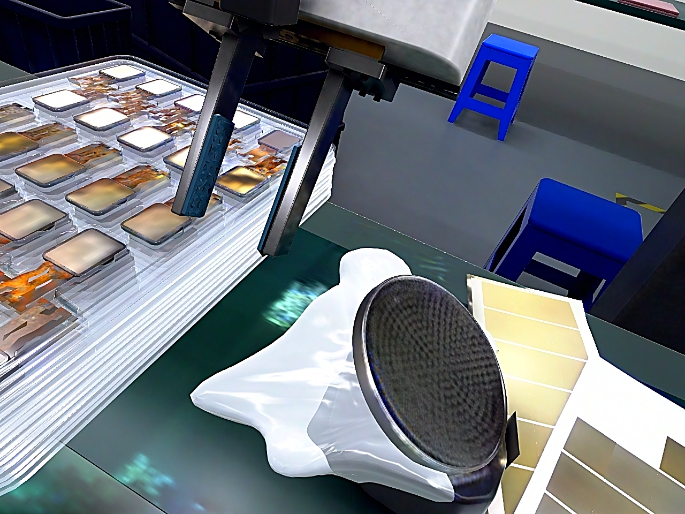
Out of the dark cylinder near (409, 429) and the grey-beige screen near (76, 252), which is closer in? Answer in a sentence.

The dark cylinder is nearer the lens.

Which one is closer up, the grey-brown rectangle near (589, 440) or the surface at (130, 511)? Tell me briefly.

The surface at (130, 511).

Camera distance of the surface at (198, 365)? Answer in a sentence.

Its depth is about 12 in.

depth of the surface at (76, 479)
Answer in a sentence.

I'd estimate 10 in.

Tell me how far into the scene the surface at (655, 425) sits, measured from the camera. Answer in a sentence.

I'd estimate 13 in.

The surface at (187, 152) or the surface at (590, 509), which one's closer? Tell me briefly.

Going with the surface at (590, 509).

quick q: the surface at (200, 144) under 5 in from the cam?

Nope

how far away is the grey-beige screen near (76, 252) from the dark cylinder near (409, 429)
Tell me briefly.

Just about 9 in.

